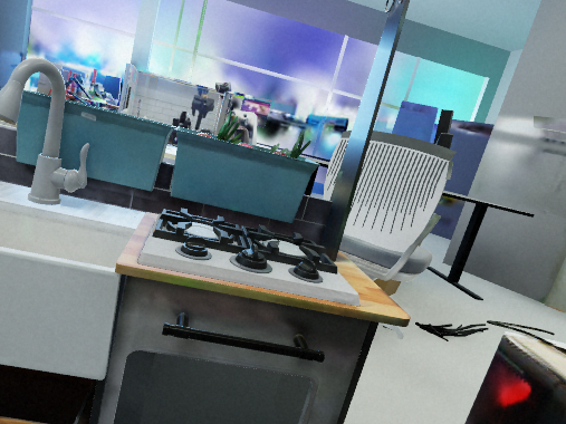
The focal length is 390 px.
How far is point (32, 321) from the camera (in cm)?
48.0
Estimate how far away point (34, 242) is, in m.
0.620
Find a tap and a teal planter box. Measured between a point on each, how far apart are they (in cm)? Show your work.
Tap: pixel (10, 115), depth ≈ 52.5 cm
Teal planter box: pixel (281, 181), depth ≈ 70.8 cm
Offset across the image ≈ 39.1 cm
Depth offset = 70.8 - 52.5 = 18.3 cm
Total distance = √(offset across the image² + depth offset²) = √(39.1² + 18.3²) = 43.2 cm
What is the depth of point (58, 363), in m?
0.495
